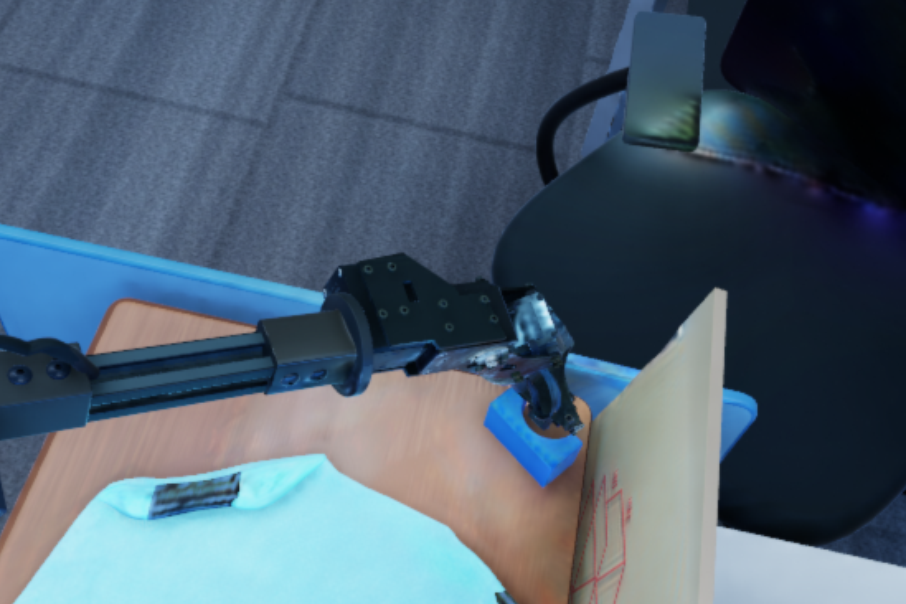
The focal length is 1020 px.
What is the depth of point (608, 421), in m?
0.673
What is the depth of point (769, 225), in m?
1.150
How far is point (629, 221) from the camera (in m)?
1.126
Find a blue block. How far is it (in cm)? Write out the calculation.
Position in the image: (561, 453)
Edges: (496, 399), (565, 468)
Span in pixels = sqrt((565 - 496)^2 + (468 - 399)^2) = 98 px
True span: about 6.3 cm
Distance from the camera = focal length * true span / span in pixels = 1020 * 6.3 / 98 = 65.6 cm
